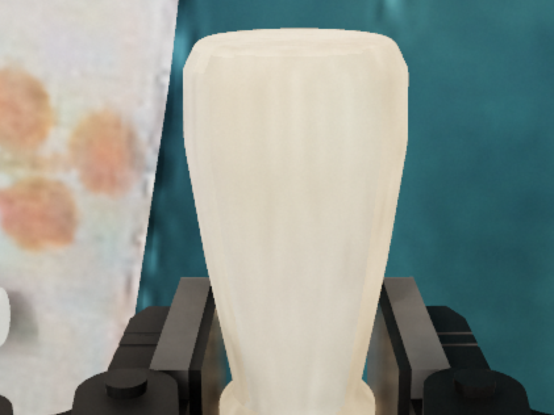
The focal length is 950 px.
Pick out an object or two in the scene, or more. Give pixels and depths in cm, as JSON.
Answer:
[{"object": "beige wooden toy", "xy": [315, 146], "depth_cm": 11.8}]

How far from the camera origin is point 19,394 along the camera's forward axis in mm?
248

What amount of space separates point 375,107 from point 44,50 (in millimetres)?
124

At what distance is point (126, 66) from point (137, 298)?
0.195 feet

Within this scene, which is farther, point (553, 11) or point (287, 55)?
point (553, 11)

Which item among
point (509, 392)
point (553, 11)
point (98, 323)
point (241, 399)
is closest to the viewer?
point (509, 392)

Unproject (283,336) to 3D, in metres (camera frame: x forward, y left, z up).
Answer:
(0.129, -0.001, -0.018)

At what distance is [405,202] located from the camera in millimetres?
233

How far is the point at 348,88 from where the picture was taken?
117mm

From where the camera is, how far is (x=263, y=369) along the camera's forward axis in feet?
0.436

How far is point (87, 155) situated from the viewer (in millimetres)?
229

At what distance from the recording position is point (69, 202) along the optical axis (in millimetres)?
233

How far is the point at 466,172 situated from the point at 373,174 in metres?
0.114

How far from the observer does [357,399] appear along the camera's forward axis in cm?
14.0

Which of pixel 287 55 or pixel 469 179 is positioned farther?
pixel 469 179

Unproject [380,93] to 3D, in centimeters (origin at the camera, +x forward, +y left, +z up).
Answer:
(12.0, -1.3, 1.4)

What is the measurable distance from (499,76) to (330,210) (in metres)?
0.117

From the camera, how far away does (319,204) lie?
0.396ft
